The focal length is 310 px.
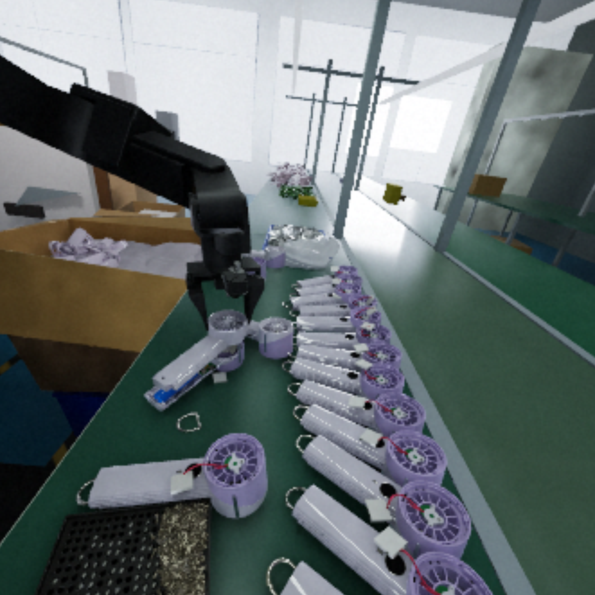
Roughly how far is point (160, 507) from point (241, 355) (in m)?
0.251

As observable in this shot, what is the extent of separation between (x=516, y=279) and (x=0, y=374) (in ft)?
7.452

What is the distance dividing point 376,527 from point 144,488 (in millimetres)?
245

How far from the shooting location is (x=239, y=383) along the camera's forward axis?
0.480 m

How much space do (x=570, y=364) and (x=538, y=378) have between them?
0.444 feet

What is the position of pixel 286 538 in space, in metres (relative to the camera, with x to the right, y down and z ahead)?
(-0.013, 0.245, 0.292)

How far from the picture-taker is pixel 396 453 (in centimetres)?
35.4

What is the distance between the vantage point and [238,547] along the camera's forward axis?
0.912ft

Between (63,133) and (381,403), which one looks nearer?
(381,403)

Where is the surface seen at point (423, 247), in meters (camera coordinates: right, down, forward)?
(0.568, -0.215, 1.461)

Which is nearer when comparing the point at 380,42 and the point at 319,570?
the point at 319,570

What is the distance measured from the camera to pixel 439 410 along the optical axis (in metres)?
0.497

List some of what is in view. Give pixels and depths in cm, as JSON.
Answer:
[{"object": "lavender fan housing", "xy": [227, 356], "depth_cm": 50.7}, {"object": "black mesh tray", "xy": [105, 561], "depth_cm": 24.1}, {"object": "fan housing shell", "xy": [423, 586], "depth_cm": 23.7}]

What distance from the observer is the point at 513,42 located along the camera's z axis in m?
1.108

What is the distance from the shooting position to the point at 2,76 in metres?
0.431

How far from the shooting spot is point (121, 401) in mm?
413

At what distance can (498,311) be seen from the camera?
89.5 cm

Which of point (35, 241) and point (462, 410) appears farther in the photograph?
point (35, 241)
